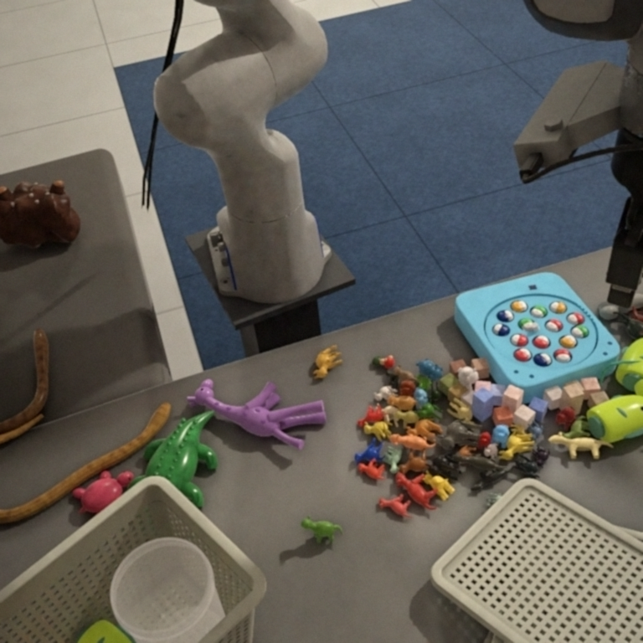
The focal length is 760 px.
spatial distance the basket lid located at 562,506 to the blue fishing game located at 519,374 - 18.2 centimetres
the basket lid located at 562,506 depth estimate - 84.8 centimetres
the spot at pixel 247,191 camera distance - 101.9 centimetres
viewer distance to the small toy animal located at 583,443 - 90.9 centimetres
measured distance the spot at pixel 25,424 to the small toy animal located at 583,443 - 70.8 centimetres
